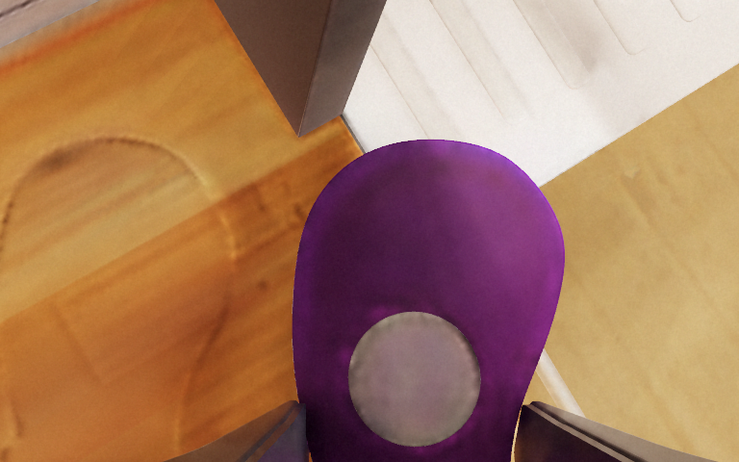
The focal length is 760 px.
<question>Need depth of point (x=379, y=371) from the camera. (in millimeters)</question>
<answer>I'd estimate 108 millimeters.</answer>
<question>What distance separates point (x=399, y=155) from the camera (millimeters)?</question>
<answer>I'd say 116 millimeters.</answer>
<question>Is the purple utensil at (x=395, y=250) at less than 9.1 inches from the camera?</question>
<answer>Yes.</answer>
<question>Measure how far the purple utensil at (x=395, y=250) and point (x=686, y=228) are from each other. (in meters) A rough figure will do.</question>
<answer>0.21 meters</answer>
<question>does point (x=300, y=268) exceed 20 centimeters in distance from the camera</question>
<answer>No.</answer>
